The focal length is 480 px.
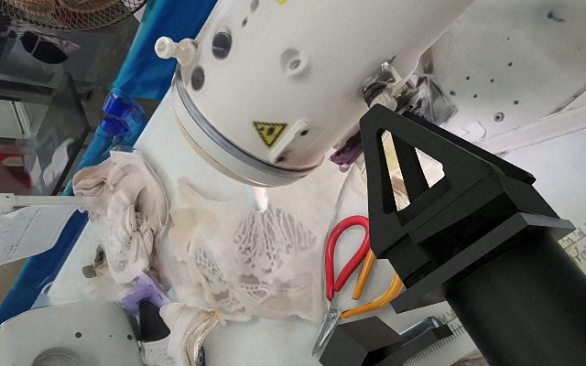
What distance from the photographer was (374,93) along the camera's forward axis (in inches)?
10.85

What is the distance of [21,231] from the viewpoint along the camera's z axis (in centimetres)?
83.4

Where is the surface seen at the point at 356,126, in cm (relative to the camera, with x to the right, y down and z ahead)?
(4.9, -4.3, 37.0)

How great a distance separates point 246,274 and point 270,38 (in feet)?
1.195

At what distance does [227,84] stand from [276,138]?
44 millimetres

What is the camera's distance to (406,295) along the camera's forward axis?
7.95 inches

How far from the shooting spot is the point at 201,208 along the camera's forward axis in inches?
25.85

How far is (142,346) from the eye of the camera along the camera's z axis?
2.566 ft

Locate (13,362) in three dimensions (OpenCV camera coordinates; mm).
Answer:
(-377, 242, 648)

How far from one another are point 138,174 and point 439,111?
1.738 feet

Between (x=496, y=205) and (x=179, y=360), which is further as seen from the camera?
(x=179, y=360)

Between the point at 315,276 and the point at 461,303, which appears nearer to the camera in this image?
the point at 461,303

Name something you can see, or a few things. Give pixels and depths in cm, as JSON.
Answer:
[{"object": "white flat strip", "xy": [575, 120], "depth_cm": 37.6}]

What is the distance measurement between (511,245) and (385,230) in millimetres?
55

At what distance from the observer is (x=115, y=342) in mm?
759

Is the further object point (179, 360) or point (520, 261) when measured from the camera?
point (179, 360)

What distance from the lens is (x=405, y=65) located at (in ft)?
0.948

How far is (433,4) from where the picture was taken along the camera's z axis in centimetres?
25.0
